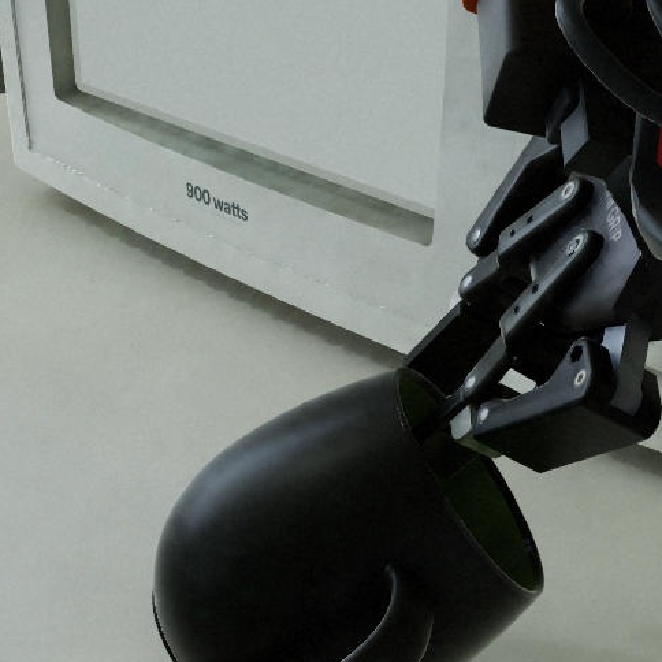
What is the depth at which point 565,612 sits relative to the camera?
541 millimetres

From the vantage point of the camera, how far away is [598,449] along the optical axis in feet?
1.337

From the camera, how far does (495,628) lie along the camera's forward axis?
435mm

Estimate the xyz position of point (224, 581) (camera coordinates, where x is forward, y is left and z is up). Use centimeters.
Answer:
(42.6, 3.2, -7.6)

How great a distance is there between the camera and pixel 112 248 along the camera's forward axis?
0.858m

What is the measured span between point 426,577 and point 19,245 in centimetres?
50.6

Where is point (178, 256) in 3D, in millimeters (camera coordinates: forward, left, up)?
(850, 89, 43)

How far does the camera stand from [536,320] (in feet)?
1.394

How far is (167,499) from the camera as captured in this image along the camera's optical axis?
0.610m

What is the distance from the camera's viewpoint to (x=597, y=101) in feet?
0.976

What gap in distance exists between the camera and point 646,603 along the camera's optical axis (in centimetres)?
54.6

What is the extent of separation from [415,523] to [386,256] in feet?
0.961

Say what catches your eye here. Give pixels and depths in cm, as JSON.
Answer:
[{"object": "cup", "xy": [312, 583], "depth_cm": 41.6}]
